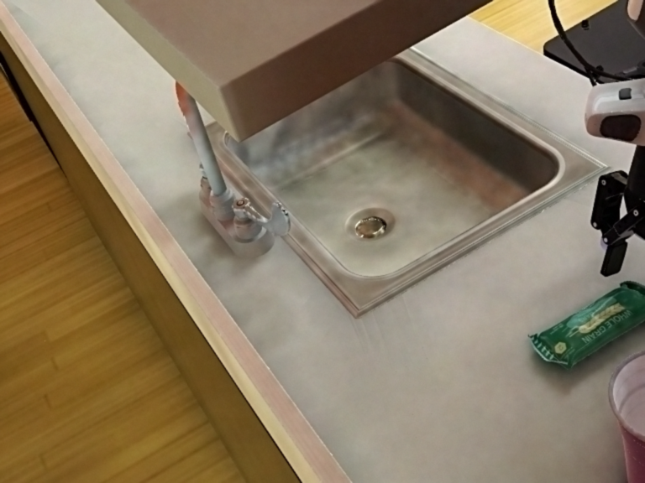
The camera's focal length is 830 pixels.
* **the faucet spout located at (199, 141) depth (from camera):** 95.6 centimetres
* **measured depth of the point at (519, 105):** 111.7 centimetres
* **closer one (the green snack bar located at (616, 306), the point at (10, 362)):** the green snack bar located at (616, 306)
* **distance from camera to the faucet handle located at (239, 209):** 96.9 centimetres
